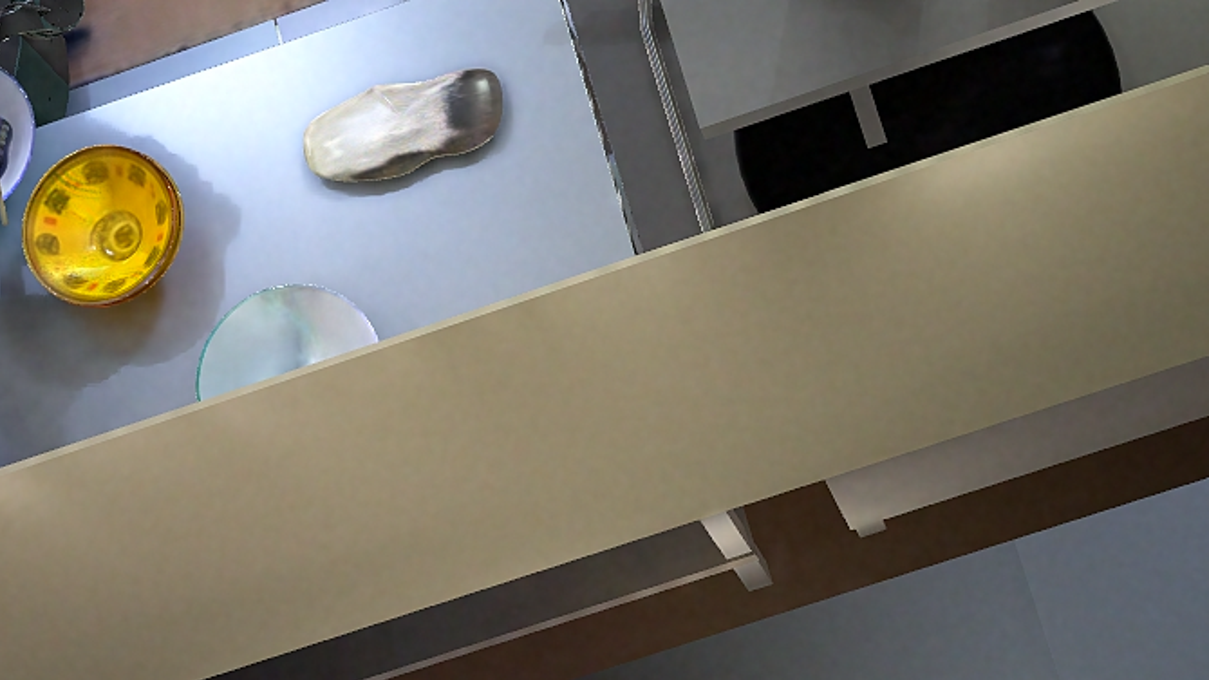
### Quick one: is the yellow patterned bowl seen at (105, 210) under 0.09 metres wide? (Y/N)
N

### Find the depth of the yellow patterned bowl seen at (105, 210). Use metres.
4.30 metres

